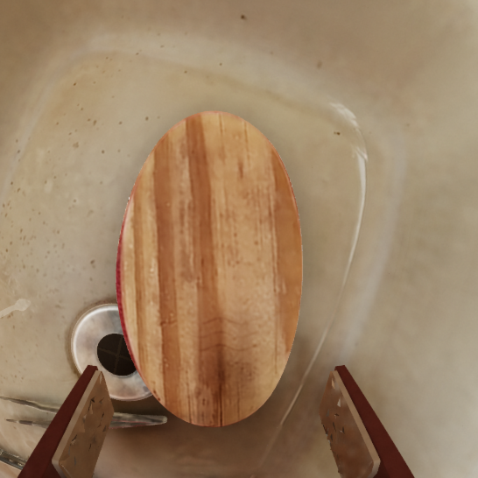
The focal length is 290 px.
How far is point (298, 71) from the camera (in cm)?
14.0
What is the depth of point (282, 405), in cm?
14.0
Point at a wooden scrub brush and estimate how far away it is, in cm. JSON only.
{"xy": [200, 363], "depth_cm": 10.6}
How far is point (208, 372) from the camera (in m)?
0.106
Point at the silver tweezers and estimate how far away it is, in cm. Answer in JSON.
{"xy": [118, 417], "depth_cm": 13.3}
